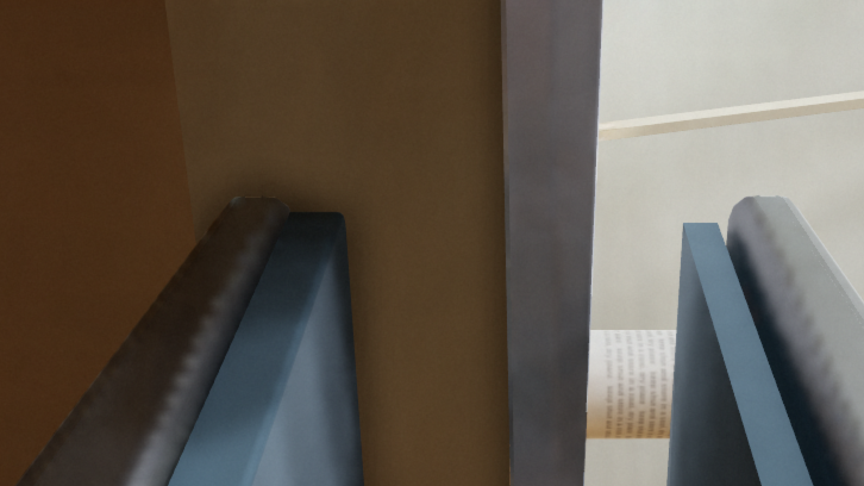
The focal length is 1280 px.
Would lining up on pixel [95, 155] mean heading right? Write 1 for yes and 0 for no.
0

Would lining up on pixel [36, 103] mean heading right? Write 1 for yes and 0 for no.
0

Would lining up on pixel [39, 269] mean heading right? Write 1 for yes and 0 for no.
0

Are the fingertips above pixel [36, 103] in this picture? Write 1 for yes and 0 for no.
0.

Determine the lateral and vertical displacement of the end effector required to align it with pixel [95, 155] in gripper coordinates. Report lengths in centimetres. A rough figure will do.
You'd move 7 centimetres left and 3 centimetres down.

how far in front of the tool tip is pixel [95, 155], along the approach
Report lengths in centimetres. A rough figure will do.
Around 12 centimetres forward.

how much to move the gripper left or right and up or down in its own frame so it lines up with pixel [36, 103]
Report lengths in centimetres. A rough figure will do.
Move 7 centimetres left and 2 centimetres down.

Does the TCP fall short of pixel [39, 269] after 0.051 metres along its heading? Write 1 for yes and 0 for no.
1

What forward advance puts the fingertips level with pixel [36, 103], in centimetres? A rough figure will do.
Around 12 centimetres to go.

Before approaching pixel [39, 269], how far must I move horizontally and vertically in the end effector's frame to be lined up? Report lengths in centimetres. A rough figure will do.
Go 8 centimetres left and 5 centimetres down.

